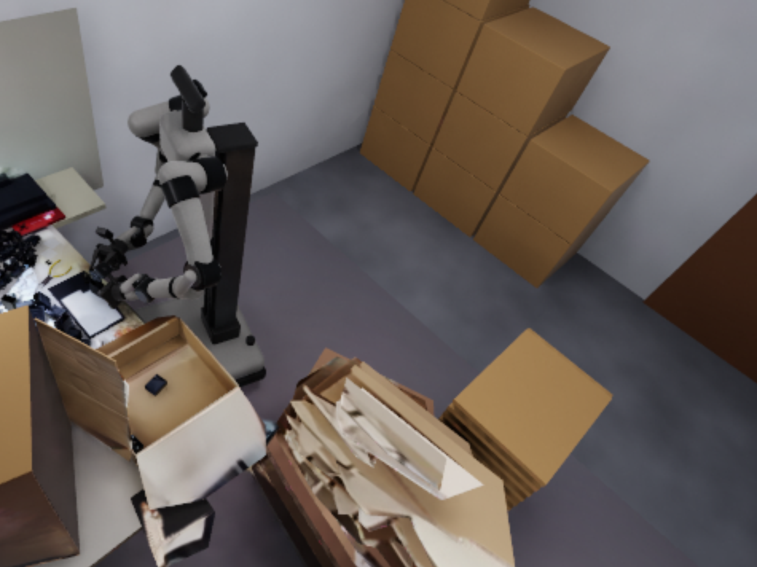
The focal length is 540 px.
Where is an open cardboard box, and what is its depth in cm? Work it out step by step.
Pixel: (215, 430)
Opposite edges: (154, 318), (215, 490)
Size in the image = sqrt((215 - 154)^2 + (490 - 318)^2) = 182 px
True size ≈ 54.9 cm
Depth = focal length * true size / size in the image = 540 * 54.9 / 182 = 162.9 cm
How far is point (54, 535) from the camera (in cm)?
117.3
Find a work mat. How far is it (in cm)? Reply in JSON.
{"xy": [88, 306], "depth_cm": 177.8}
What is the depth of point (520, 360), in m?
1.818
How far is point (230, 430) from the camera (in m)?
1.532
